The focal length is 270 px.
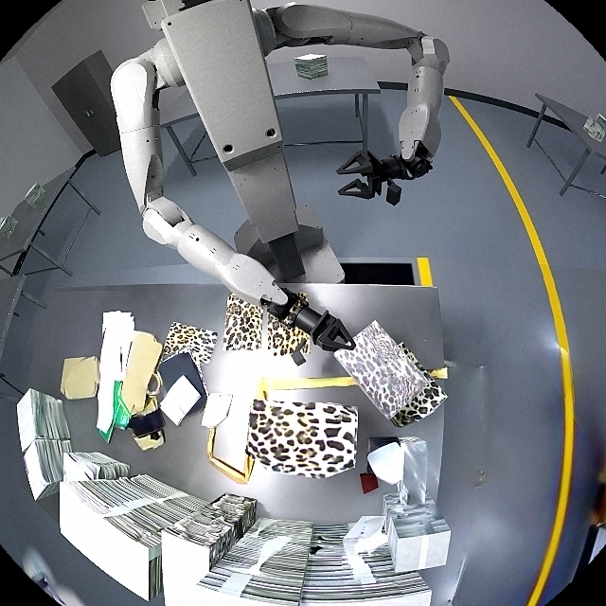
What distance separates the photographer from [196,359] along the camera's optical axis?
2.561ft

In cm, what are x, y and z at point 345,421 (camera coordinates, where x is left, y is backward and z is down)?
(-7.6, -44.4, 21.4)

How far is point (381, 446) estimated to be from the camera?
0.533 metres

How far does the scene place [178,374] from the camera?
0.764m

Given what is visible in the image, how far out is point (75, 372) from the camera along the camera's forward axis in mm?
826

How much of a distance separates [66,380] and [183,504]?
80.0 centimetres

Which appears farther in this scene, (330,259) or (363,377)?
(330,259)

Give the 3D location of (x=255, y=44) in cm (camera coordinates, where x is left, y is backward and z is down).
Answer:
(10.3, -37.5, -55.4)

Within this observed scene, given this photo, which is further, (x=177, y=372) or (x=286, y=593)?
(x=177, y=372)

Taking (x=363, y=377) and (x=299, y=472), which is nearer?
(x=299, y=472)

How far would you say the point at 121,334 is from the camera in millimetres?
865

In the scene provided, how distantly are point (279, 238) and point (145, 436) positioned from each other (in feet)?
3.020

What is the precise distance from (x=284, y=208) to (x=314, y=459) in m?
0.821

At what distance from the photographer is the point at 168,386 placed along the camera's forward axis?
29.61 inches

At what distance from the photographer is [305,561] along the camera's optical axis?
33.5cm

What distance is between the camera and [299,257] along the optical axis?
1.273 meters

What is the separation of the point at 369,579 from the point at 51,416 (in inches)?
47.99
